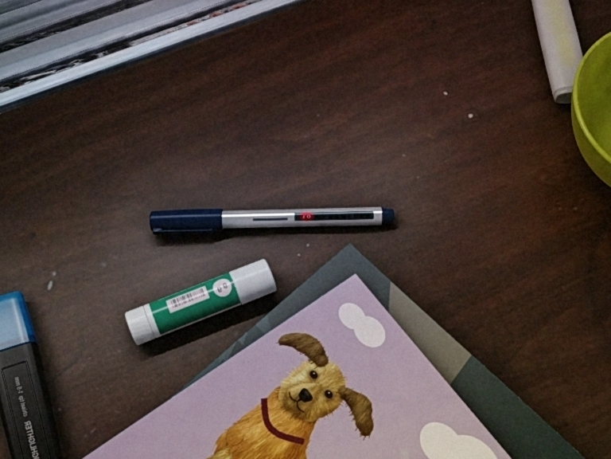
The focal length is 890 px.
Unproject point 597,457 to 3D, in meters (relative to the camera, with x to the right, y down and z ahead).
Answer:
(0.152, 0.119, 0.466)

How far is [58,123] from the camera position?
22.05 inches

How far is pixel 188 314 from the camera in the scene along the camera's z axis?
1.594ft

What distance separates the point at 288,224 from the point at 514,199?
5.33 inches

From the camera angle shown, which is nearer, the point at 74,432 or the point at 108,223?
the point at 74,432

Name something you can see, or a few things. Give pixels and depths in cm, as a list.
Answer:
- white marker [328,217]: 51.7 cm
- pale yellow highlighter [546,21]: 57.0 cm

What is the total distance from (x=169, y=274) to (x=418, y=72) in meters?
0.204

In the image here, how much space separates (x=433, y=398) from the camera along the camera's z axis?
0.437 meters

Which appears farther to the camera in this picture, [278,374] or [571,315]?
[571,315]

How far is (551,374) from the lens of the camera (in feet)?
1.592

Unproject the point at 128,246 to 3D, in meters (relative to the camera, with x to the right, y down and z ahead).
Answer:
(-0.103, 0.010, 0.523)

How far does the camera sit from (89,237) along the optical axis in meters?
0.526

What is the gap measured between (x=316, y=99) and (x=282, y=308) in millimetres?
158

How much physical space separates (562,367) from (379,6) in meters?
0.264

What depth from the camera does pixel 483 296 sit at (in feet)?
1.658

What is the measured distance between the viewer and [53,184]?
54.2 centimetres

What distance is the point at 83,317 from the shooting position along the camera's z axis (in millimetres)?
504

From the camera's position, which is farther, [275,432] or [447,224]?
[447,224]
